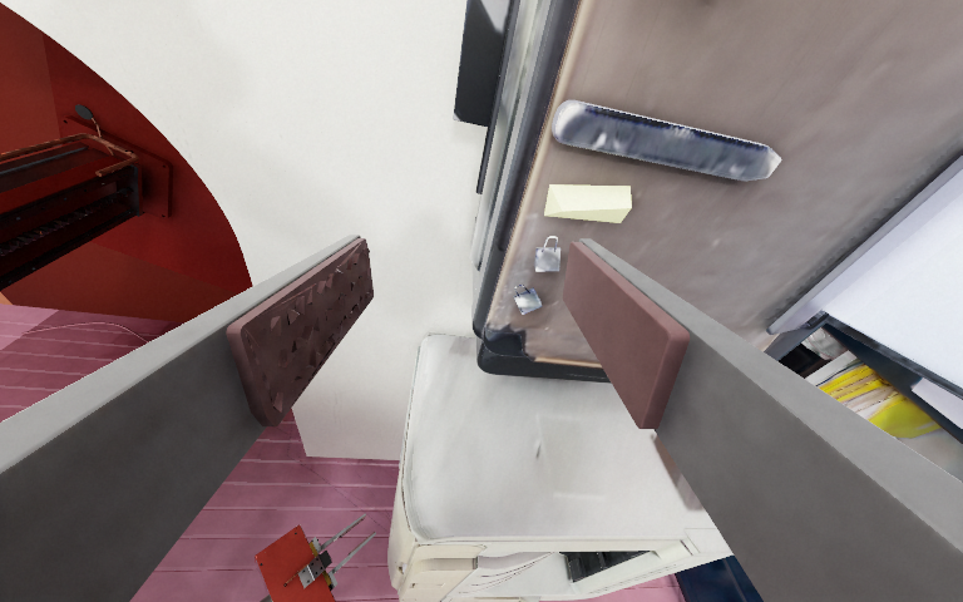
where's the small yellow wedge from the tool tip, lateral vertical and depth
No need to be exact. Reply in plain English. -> Looks like 7 centimeters to the right, 1 centimeter up and 8 centimeters forward.
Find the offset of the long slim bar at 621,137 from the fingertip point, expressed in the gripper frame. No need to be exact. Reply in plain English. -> Move the gripper 7 centimeters to the right, 4 centimeters up and 8 centimeters forward.
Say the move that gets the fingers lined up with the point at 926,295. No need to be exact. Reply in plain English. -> Move 32 centimeters to the right and 6 centimeters down to align with the point at 926,295.
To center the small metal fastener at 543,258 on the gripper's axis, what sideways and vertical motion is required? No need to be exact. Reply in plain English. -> In the end effector's frame, pointing the fingers straight at the small metal fastener at 543,258 calls for a shift of 4 centimeters to the right and 3 centimeters down.
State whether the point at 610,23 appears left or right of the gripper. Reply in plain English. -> I'm going with right.
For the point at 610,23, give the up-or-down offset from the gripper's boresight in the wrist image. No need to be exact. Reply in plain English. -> That's 8 centimeters up, gripper frame.
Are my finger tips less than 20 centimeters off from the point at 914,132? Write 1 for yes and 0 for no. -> 0
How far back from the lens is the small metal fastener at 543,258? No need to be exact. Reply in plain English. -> It's 20 centimeters away.
